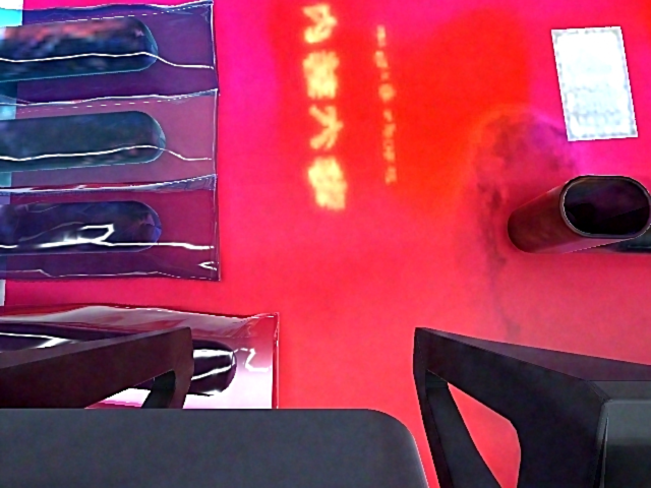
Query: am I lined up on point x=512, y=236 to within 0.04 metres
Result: no
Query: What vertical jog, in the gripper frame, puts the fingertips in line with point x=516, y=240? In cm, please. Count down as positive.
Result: -1.5
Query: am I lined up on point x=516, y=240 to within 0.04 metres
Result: no
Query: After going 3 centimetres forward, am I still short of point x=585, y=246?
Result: yes
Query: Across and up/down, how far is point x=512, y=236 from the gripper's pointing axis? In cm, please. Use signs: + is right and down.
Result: (9.1, -1.6)
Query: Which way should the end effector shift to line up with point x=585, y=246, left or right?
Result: right
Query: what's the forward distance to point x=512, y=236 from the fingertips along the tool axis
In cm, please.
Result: 7.3
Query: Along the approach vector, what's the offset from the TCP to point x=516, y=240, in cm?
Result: 7.1
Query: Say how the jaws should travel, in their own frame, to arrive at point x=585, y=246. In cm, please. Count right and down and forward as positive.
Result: (10.9, -1.8, 4.9)
